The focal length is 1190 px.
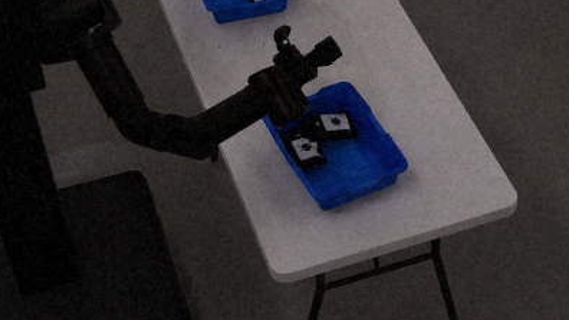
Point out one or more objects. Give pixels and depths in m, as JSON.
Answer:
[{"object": "blue bin", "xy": [372, 149], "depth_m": 2.826}]

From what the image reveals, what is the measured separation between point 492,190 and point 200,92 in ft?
2.55

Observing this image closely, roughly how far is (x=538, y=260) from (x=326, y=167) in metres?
1.01

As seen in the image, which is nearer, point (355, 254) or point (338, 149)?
point (355, 254)

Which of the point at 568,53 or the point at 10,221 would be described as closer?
the point at 10,221

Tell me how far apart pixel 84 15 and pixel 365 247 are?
802 mm

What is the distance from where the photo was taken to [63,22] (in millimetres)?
2351

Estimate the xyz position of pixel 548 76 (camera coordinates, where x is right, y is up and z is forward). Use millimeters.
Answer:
(899, 284, 4025)

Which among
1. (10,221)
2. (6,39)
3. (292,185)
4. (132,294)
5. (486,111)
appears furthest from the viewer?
(486,111)

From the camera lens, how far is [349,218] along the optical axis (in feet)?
8.86

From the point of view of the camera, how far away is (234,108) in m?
2.47

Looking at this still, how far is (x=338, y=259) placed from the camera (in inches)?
103.50

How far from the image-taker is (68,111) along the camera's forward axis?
404.5 cm

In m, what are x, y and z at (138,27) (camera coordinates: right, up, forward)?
(-0.524, 0.475, 4.306)

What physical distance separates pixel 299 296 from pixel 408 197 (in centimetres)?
84.9

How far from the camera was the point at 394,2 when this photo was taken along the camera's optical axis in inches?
125.56

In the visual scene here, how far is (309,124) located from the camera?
285.8cm

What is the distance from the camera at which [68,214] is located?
3.39 meters
